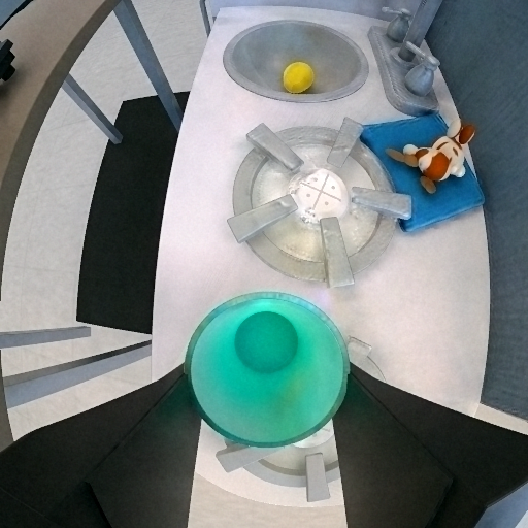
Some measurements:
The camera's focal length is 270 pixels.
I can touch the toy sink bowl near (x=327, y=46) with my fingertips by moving 0.079 m right, 0.316 m up and 0.157 m forward.
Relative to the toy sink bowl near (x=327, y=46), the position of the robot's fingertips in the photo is lower.
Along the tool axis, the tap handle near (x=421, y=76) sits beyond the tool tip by 0.083 m.
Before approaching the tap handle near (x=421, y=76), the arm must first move 0.148 m right and 0.218 m up.
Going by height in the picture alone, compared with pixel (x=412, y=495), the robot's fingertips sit higher.
